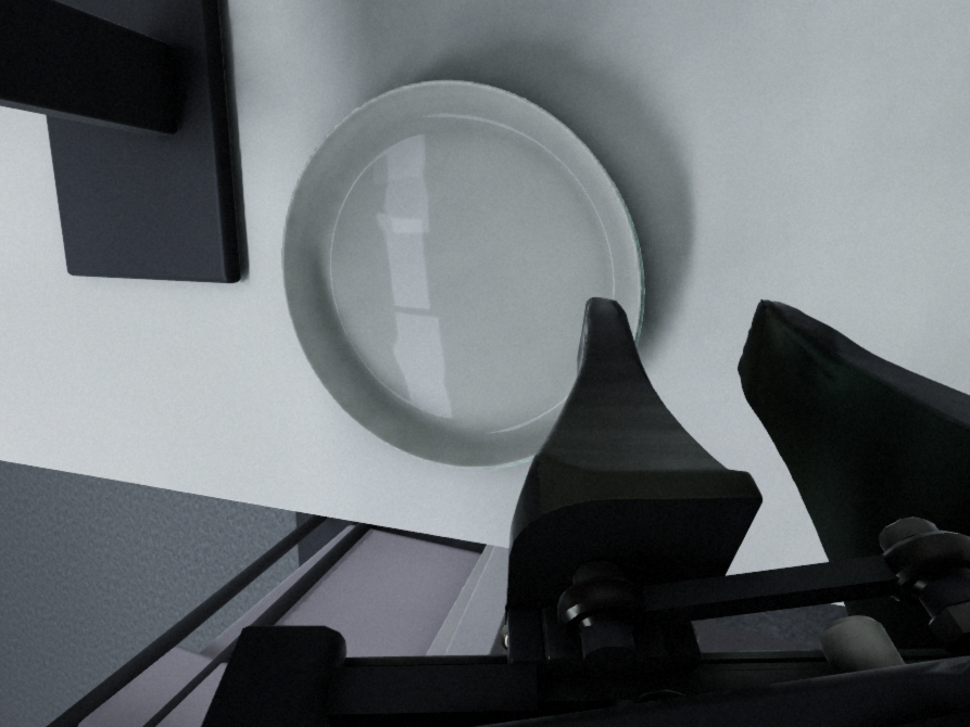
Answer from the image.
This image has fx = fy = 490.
remaining fingertip advance to the monitor stand at <141, 106>, in centimetres?
Roughly 19.8 cm.
Do we move right or left to line up with the monitor stand at <141, 106>?
Left.
does the gripper need to shift right to line up with the point at <866, 221>
Answer yes or no.
Yes.
How far across, left or right, is the grey plate at <473, 206> from the jaws, in centimetres?
6.1 cm left.
